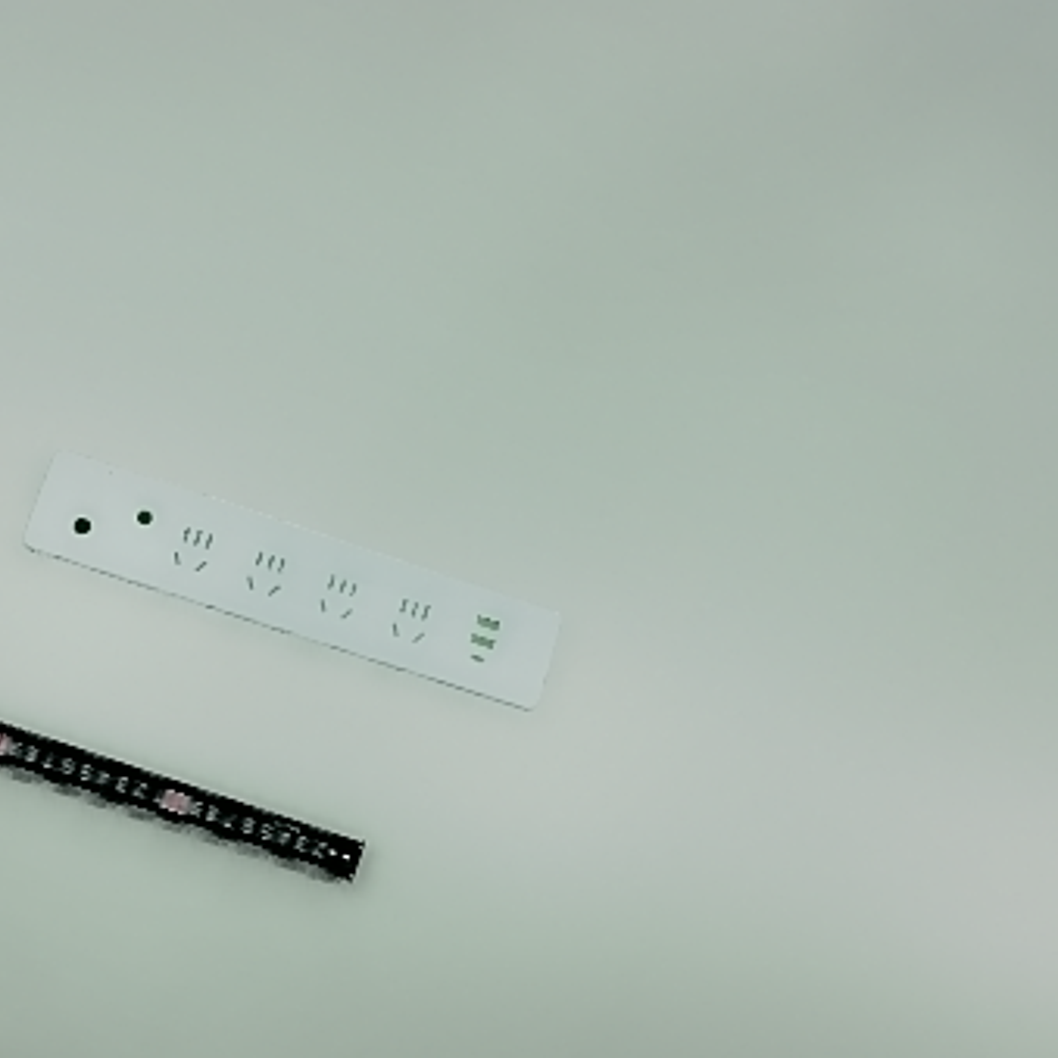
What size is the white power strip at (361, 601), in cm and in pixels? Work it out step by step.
Real span ~ 29.7 cm
Edge pixels: (37, 496), (548, 662)
Apparent span = sqrt((548 - 37)**2 + (662 - 496)**2) = 537 px
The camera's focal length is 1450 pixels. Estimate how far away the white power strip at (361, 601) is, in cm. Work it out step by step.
Depth = focal length * real span / apparent span = 1450 * 29.7 / 537 = 80.2 cm
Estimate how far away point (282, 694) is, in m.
0.794
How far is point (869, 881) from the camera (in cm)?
81.8
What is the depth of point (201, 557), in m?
0.797
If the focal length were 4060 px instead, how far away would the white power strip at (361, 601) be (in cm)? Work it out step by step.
Depth = focal length * real span / apparent span = 4060 * 29.7 / 537 = 224.5 cm
